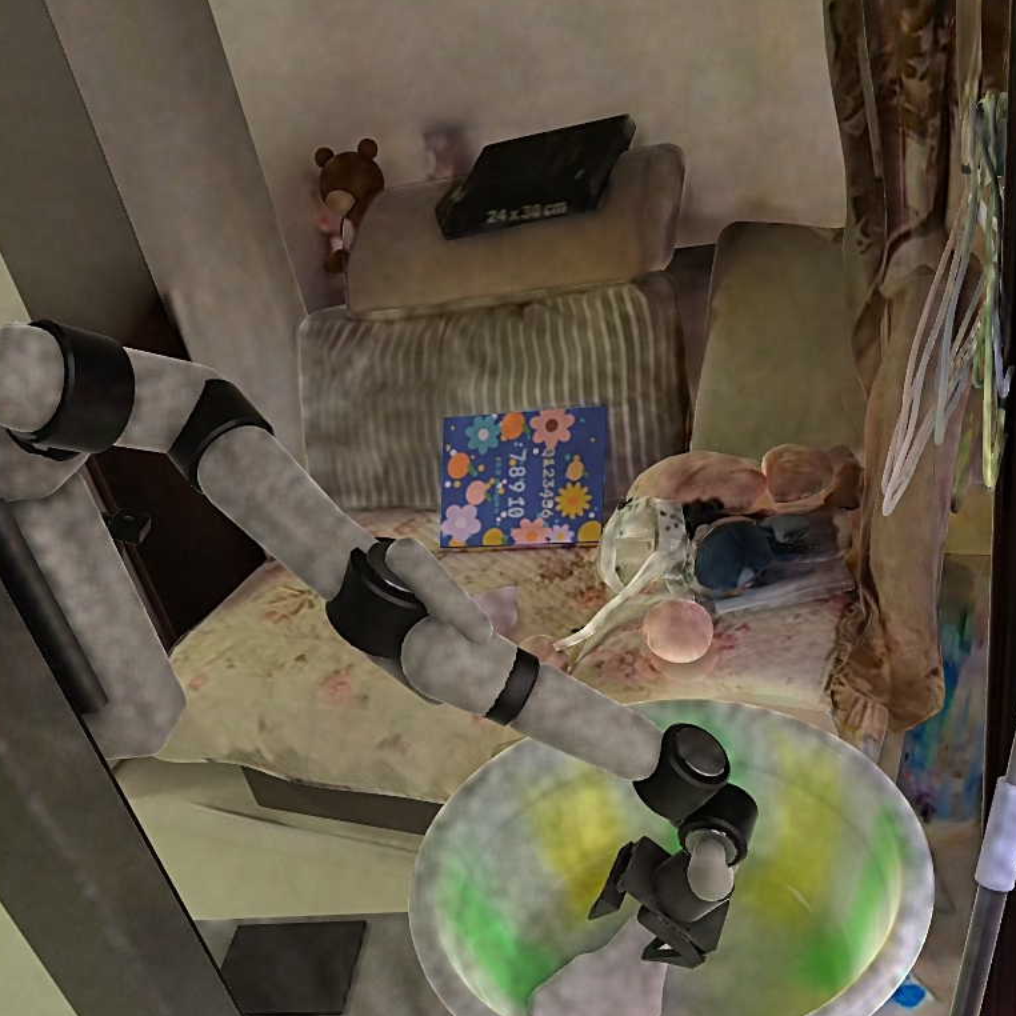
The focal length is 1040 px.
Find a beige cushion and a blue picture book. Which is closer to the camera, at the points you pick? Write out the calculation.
Beige cushion: pixel (380, 255), depth: about 196.9 cm
Blue picture book: pixel (534, 504), depth: about 178.6 cm
Comparison: 178.6 < 196.9
Closer: blue picture book
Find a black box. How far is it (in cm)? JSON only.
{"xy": [552, 184], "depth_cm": 178.1}
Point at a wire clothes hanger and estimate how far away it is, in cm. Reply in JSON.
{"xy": [992, 464], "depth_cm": 78.7}
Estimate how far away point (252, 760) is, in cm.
173.9
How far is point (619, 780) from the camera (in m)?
1.204
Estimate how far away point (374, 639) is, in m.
0.843
